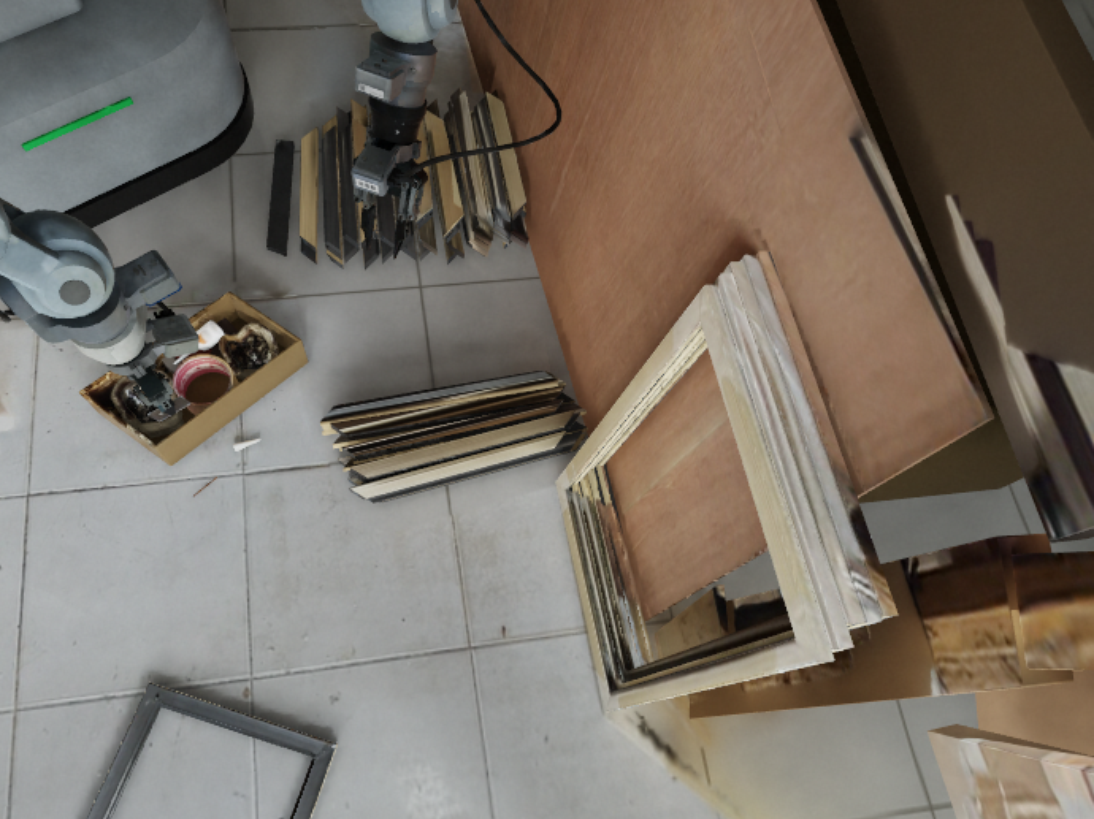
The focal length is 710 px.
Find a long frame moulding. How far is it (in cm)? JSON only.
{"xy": [365, 409], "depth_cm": 103.4}
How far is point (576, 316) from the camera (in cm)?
107.8
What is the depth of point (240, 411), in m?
1.069
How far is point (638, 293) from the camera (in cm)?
89.0
